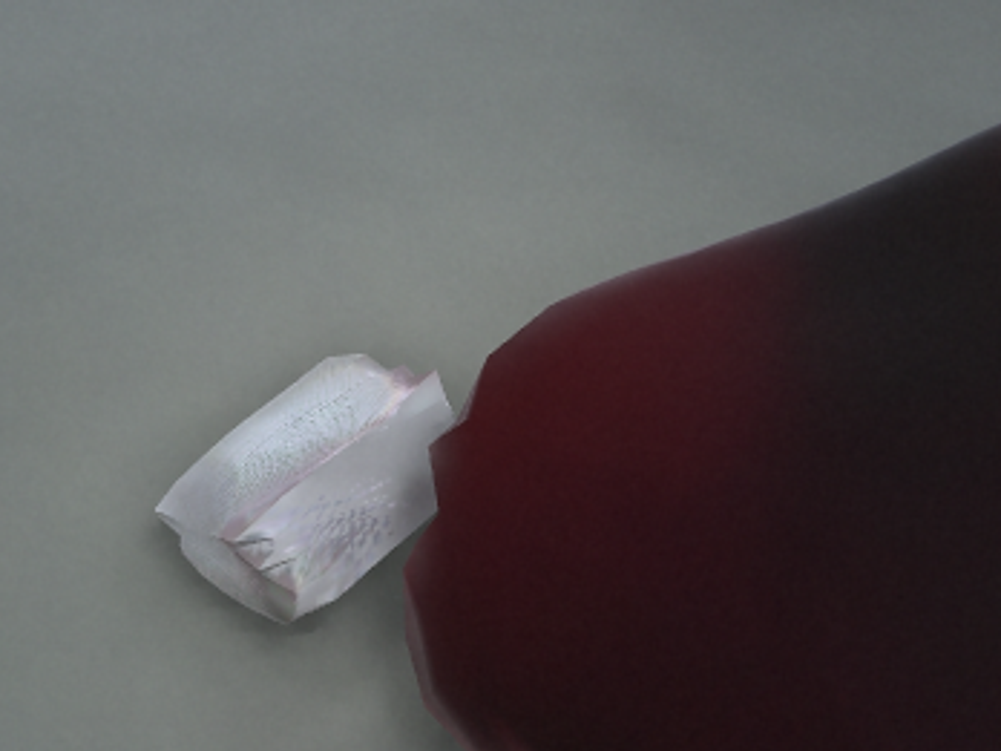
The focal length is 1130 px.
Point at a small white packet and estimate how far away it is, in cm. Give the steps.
Position in the image: (369, 456)
Endpoints: (207, 580), (439, 378)
Size in the image = √((439 - 207)² + (580 - 378)²) = 308 px
Actual size ≈ 5.4 cm
Depth = focal length · actual size / size in the image = 1130 · 5.4 / 308 = 19.8 cm
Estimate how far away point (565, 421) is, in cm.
16.5
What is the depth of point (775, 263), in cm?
17.7
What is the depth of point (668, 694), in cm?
14.1
